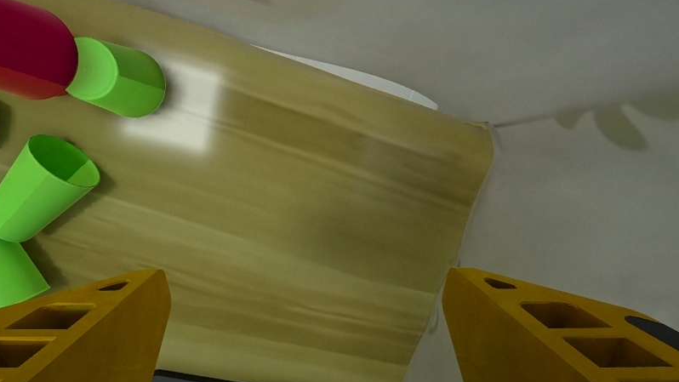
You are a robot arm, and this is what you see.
Which direction and how far sideways to align the fingertips with the green cup at pixel (59, 168), in cm? 22.5 cm left
Still short of the green cup at pixel (59, 168) after the jaws advance 50 cm straight ahead? Yes or no? no
